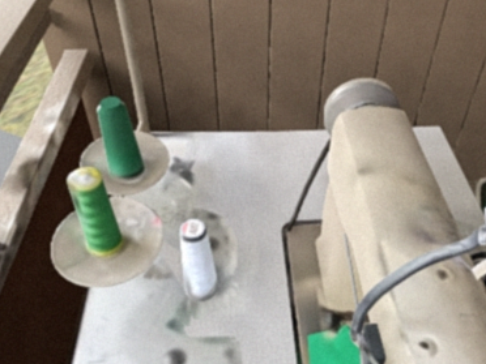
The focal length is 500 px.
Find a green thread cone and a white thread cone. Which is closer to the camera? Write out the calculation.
Green thread cone: pixel (124, 157), depth ≈ 63.5 cm
White thread cone: pixel (195, 264), depth ≈ 57.3 cm
Compare the depths: 57.3 < 63.5
Closer to the camera: white thread cone
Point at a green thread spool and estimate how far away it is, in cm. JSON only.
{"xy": [82, 192], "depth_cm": 50.4}
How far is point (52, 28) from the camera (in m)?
1.381
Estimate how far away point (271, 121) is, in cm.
162.1
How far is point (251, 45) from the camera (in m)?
1.433
